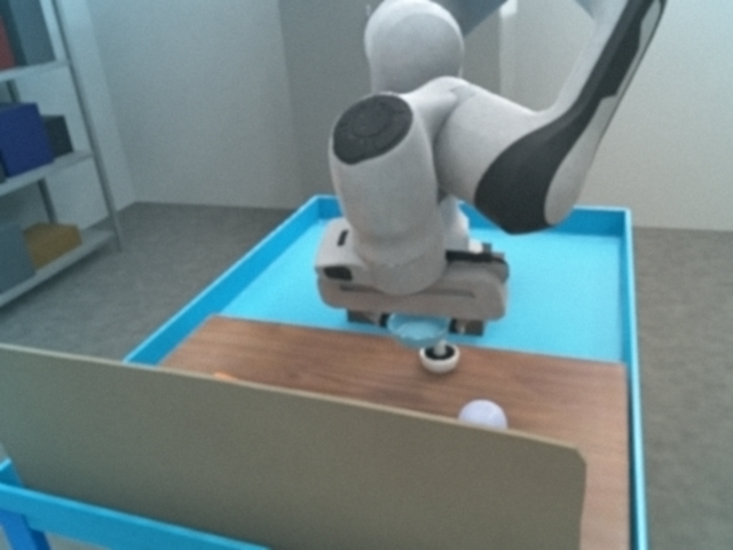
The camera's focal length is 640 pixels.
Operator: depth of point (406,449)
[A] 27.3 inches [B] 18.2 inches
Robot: B
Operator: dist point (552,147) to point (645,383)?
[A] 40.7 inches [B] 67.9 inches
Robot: B
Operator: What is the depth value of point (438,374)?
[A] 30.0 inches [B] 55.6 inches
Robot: A
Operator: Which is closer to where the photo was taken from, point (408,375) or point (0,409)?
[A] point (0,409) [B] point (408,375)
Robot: A
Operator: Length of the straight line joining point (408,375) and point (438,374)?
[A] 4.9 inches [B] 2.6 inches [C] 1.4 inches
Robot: C
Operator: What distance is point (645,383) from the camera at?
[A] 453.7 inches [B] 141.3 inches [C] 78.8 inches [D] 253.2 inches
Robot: C
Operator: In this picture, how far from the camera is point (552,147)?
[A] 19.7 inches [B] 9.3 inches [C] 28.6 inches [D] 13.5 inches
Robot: A
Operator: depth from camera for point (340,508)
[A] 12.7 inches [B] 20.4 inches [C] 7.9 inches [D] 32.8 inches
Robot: B
